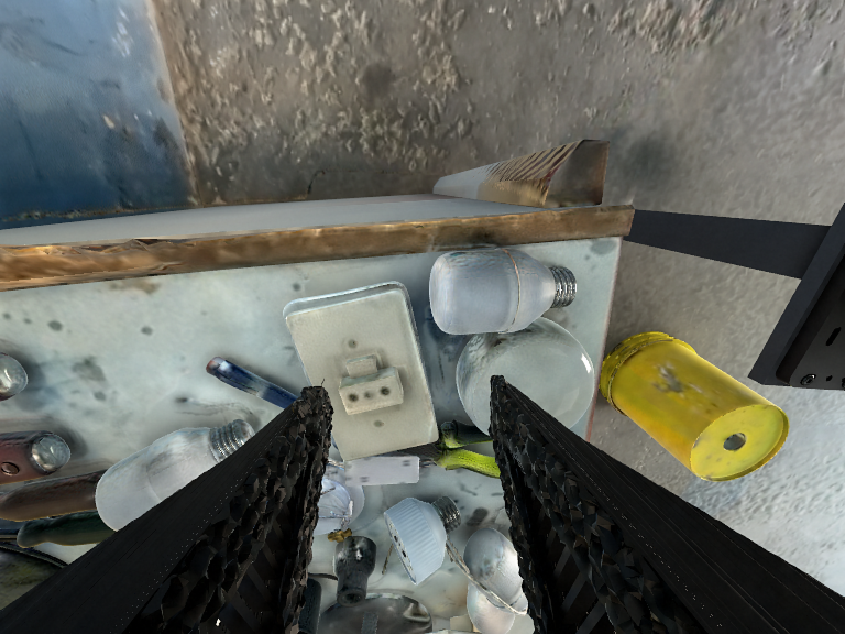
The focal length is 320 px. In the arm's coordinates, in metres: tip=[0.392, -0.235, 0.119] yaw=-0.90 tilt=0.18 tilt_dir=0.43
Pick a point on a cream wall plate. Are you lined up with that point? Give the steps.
Cream wall plate: pixel (387, 402)
Going straight down, the gripper lands at: (401, 304)
Offset right in the picture: about -0.011 m
Offset up in the picture: about -0.058 m
Picture right, in the arm's axes = (cos(yaw), sin(yaw)) = (cos(-0.90), sin(-0.90)) = (0.622, -0.783)
Picture up, in the arm's axes = (-sin(yaw), cos(yaw)) = (0.783, 0.622)
Move = offset right * picture right + offset up * picture up = -0.011 * (0.622, -0.783) + (-0.058) * (0.783, 0.622) = (-0.052, -0.027) m
Goal = tip + move = (0.392, -0.235) + (-0.052, -0.027) = (0.340, -0.262) m
Length of the move = sqrt((-0.052)^2 + (-0.027)^2) = 0.059 m
Lined up (within 0.02 m)? 0.059 >= 0.02, so no
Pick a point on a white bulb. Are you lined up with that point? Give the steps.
White bulb: pixel (464, 305)
Going straight down, the gripper lands at: (401, 304)
Offset right in the picture: about 0.032 m
Offset up in the picture: about 0.004 m
Picture right, in the arm's axes = (cos(yaw), sin(yaw)) = (cos(-0.90), sin(-0.90)) = (0.622, -0.783)
Picture up, in the arm's axes = (-sin(yaw), cos(yaw)) = (0.783, 0.622)
Move = offset right * picture right + offset up * picture up = 0.032 * (0.622, -0.783) + 0.004 * (0.783, 0.622) = (0.023, -0.023) m
Goal = tip + move = (0.392, -0.235) + (0.023, -0.023) = (0.415, -0.258) m
Length of the move = sqrt(0.023^2 + (-0.023)^2) = 0.033 m
Lined up (within 0.02 m)? 0.033 >= 0.02, so no
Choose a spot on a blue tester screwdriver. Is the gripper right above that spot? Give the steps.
Blue tester screwdriver: pixel (255, 383)
Going straight down, the gripper lands at: (401, 304)
Offset right in the picture: about -0.099 m
Offset up in the picture: about -0.059 m
Picture right, in the arm's axes = (cos(yaw), sin(yaw)) = (cos(-0.90), sin(-0.90)) = (0.622, -0.783)
Picture up, in the arm's axes = (-sin(yaw), cos(yaw)) = (0.783, 0.622)
Move = offset right * picture right + offset up * picture up = -0.099 * (0.622, -0.783) + (-0.059) * (0.783, 0.622) = (-0.108, 0.041) m
Goal = tip + move = (0.392, -0.235) + (-0.108, 0.041) = (0.284, -0.194) m
Length of the move = sqrt((-0.108)^2 + 0.041^2) = 0.116 m
Lined up (within 0.02 m)? 0.116 >= 0.02, so no
